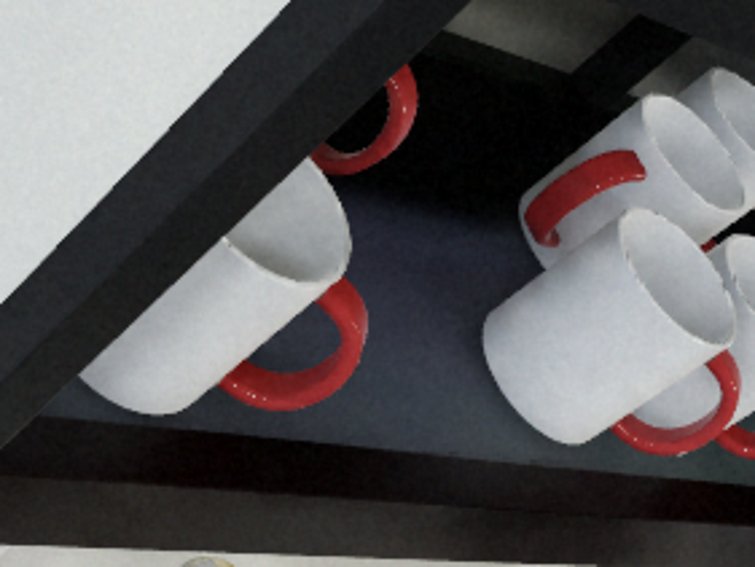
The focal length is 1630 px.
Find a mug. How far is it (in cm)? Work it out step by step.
Position in the image: (589, 353)
Endpoints: (534, 427), (722, 283)
Size in pixels = √((722 - 534)² + (427 - 283)²) = 237 px
True size ≈ 11.9 cm
Depth = focal length × true size / size in pixels = 1630 × 11.9 / 237 = 81.8 cm
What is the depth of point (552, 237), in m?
0.892
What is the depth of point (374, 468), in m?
0.702
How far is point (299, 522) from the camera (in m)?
0.687
